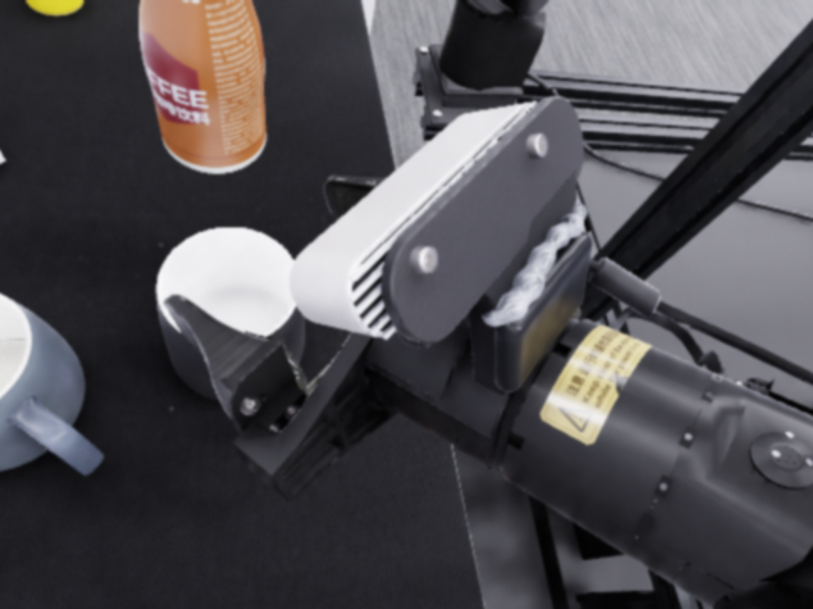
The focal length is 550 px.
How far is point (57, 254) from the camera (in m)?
0.41
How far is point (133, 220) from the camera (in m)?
0.43
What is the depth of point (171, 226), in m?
0.44
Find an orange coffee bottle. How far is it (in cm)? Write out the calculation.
Position in the image: (206, 107)
Edge pixels: (151, 87), (263, 87)
Span in pixels = 263 - 151 = 112 px
Physical span ≈ 5.4 cm
Distance = focal length × physical span / span in pixels = 550 × 5.4 / 112 = 26.5 cm
